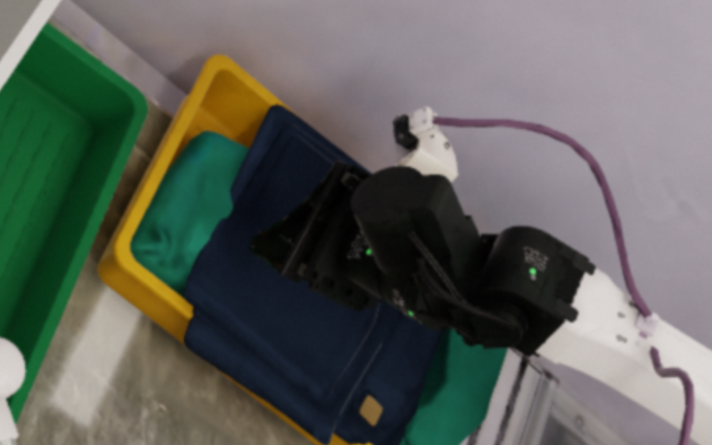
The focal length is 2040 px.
In this picture, how far from the camera is pixel (422, 165)? Answer in centimetres. Answer: 159
depth check: pixel (554, 434) vs pixel (623, 387), which is farther Answer: pixel (554, 434)
Could you estimate how far the yellow tray at pixel (231, 90) is from the camera? Answer in centimetres. Answer: 184
Check whether the distance from the camera to pixel (565, 79) is below 390 centimetres. Reply YES or NO. Answer: YES.
Guess how far pixel (481, 404) is from the lens. Answer in centimetres. Answer: 186
Distance of pixel (406, 54) from the lens? Answer in centimetres. Answer: 178
How far away does pixel (47, 35) sit from the point where this was shot? Answer in centimetres. Answer: 171
Measure the straight-line distance from the yellow tray at pixel (231, 90) to pixel (554, 434). Answer in centimetres. Answer: 48
